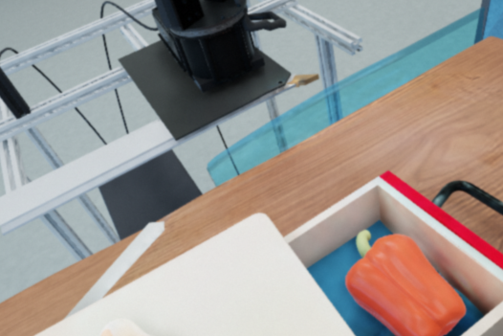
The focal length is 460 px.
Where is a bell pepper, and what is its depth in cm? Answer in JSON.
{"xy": [410, 293], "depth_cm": 23.7}
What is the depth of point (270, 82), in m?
0.56
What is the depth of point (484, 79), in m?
0.49
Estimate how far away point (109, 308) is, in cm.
25.2
